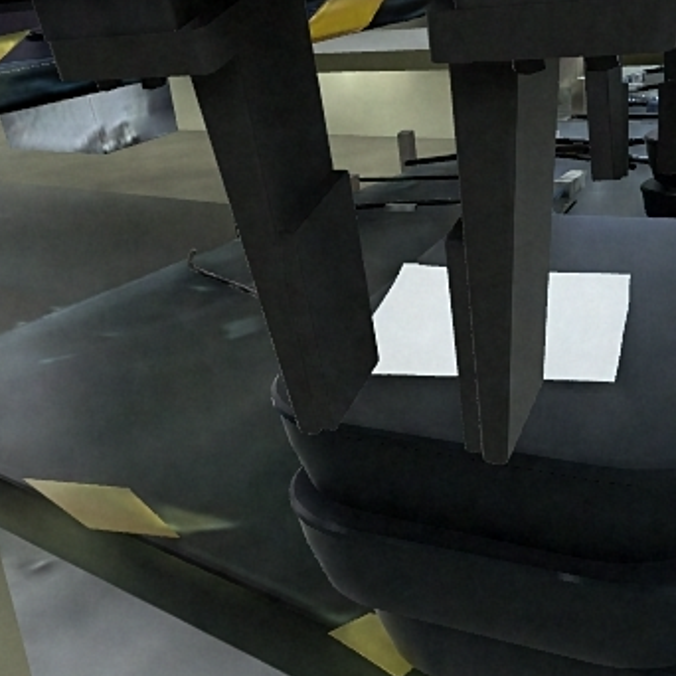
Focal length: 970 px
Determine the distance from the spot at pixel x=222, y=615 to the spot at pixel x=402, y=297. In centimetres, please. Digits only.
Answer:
12.3
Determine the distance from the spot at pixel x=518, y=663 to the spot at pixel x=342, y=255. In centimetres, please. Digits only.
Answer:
12.2
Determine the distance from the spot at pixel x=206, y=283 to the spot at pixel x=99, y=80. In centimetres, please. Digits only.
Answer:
46.8
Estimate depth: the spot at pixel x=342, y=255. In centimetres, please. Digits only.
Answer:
17.1
